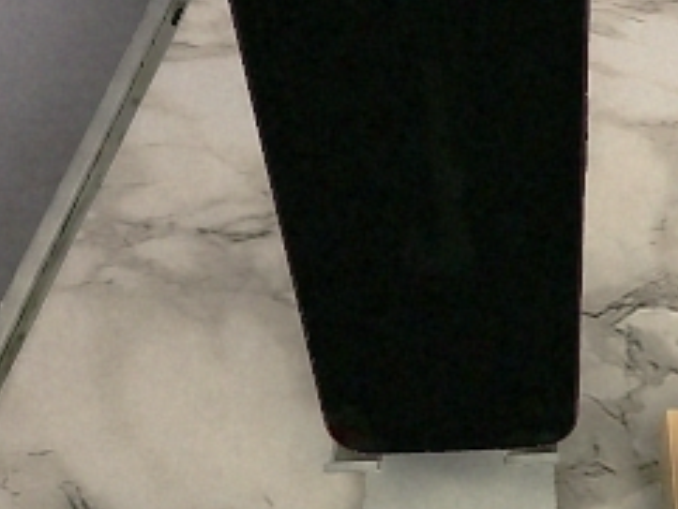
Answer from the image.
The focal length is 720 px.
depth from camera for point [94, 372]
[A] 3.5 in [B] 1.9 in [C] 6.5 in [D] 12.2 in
D
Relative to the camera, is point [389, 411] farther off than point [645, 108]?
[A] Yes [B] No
B
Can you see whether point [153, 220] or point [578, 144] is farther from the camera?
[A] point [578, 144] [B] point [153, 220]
B
